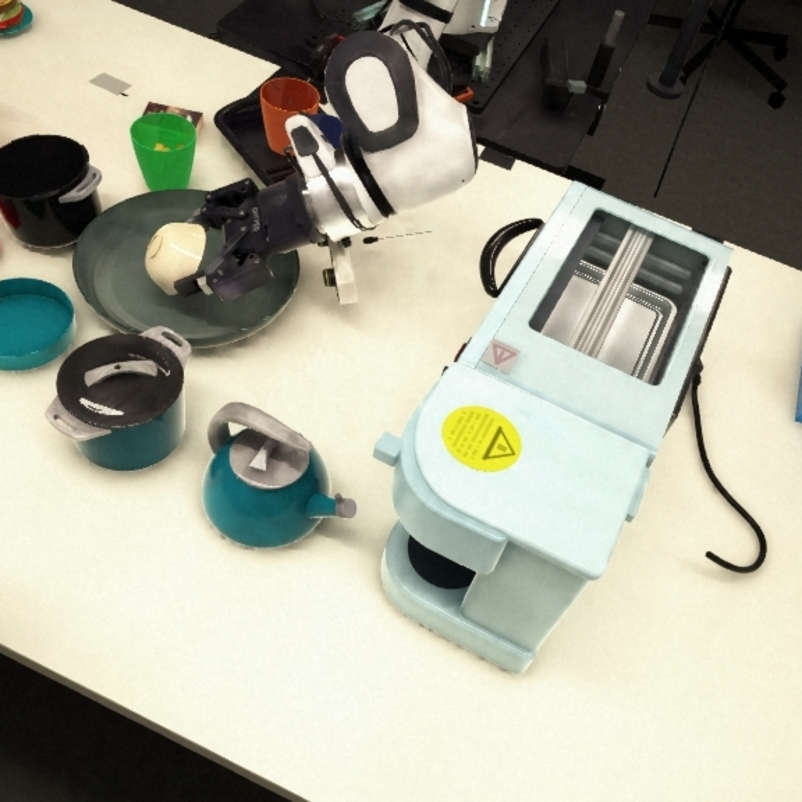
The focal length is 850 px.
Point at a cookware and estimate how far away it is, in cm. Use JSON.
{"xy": [96, 371], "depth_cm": 77.8}
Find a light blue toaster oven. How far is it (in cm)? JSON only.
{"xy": [469, 458], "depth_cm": 64.8}
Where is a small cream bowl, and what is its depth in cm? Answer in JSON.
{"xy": [184, 240], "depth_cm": 88.9}
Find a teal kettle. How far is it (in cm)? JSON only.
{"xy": [259, 524], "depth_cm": 76.9}
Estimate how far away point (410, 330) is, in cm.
100.5
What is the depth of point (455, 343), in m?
1.005
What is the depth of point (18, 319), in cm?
91.5
